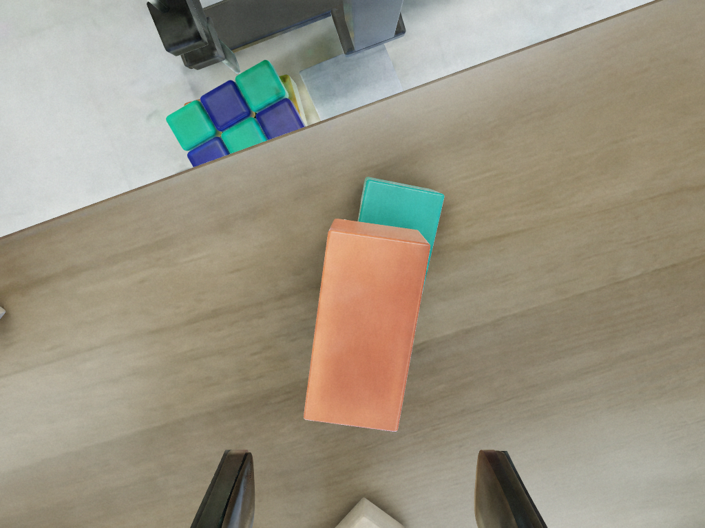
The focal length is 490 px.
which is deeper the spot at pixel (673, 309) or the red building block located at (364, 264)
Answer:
spot at pixel (673, 309)
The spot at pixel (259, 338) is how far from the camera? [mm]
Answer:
226
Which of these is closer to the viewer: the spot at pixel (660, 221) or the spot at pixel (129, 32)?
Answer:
spot at pixel (660, 221)
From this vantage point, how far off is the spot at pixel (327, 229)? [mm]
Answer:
215
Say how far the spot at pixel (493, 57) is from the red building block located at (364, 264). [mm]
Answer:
830
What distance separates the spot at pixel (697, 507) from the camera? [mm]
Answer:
242
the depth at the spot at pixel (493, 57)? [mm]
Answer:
852
